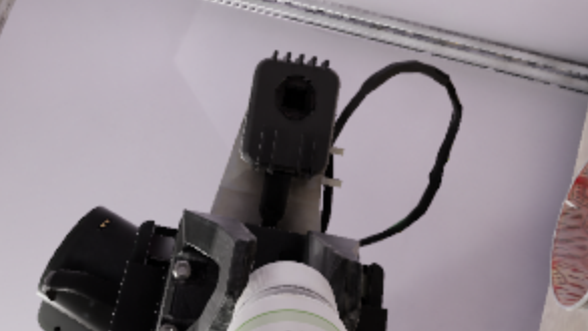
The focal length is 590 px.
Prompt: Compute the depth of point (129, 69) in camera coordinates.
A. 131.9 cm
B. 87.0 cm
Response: B

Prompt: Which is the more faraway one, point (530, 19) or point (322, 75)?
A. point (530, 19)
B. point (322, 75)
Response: A

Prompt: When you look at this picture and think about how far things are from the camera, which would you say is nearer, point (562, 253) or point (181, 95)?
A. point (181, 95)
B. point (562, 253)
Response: B

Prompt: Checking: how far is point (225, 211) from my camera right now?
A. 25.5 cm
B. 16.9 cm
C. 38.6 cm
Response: A

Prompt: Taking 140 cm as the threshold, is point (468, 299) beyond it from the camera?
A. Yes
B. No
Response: B

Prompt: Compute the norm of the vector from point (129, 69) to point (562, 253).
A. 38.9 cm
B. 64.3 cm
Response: B

